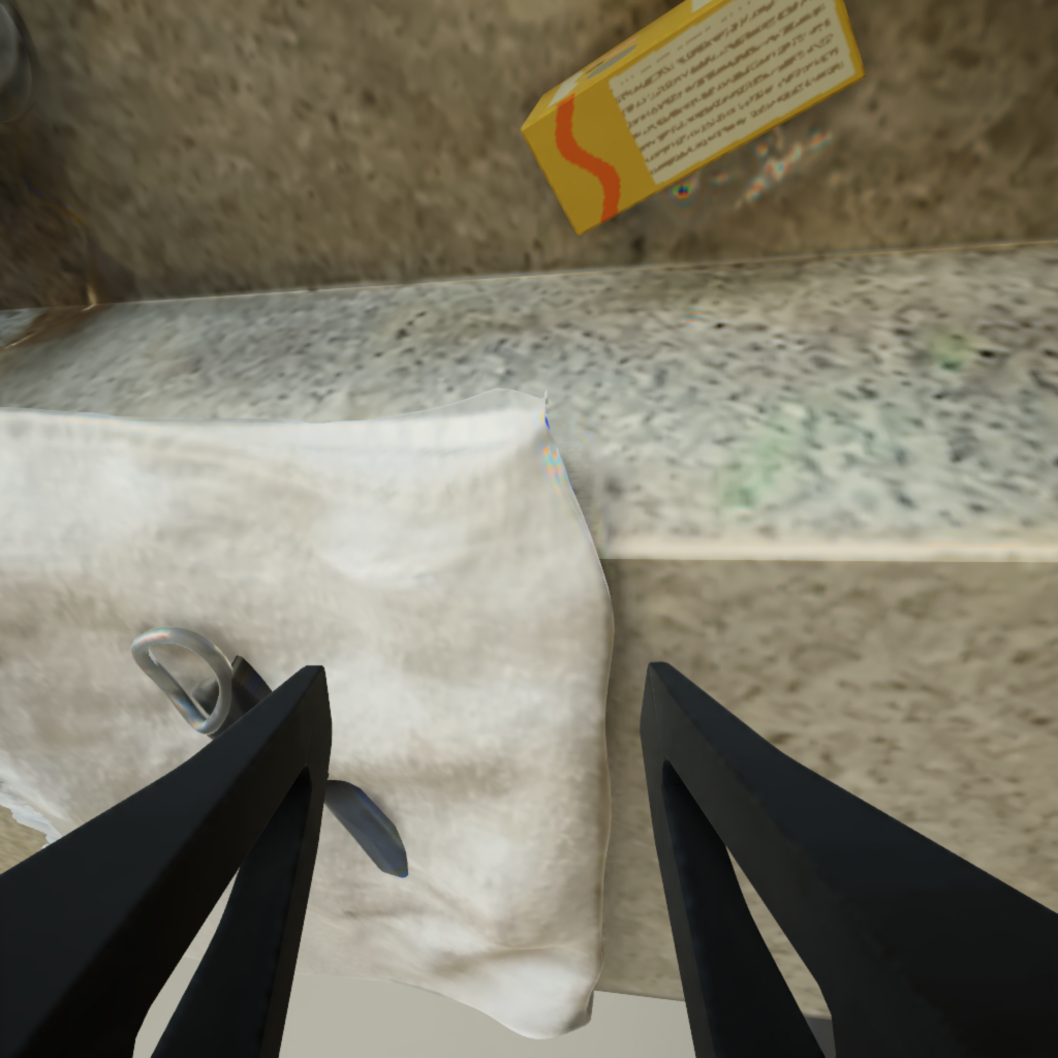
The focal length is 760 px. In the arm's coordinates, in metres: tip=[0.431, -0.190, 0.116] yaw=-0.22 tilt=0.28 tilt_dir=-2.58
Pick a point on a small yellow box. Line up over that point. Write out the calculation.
Small yellow box: at (617, 119)
Where the gripper would land: (520, 563)
Offset right in the picture ≈ 0.004 m
Offset up in the picture ≈ 0.050 m
Picture right, in the arm's axes = (cos(yaw), sin(yaw)) = (cos(-0.22), sin(-0.22)) = (0.976, -0.218)
Picture up, in the arm's axes = (-sin(yaw), cos(yaw)) = (0.218, 0.976)
Move = offset right × picture right + offset up × picture up = 0.004 × (0.976, -0.218) + 0.050 × (0.218, 0.976) = (0.015, 0.048) m
Goal = tip + move = (0.431, -0.190) + (0.015, 0.048) = (0.446, -0.142) m
Length of the move = √(0.015² + 0.048²) = 0.050 m
Lined up before moving (within 0.02 m)? 0.050 ≥ 0.02, so no
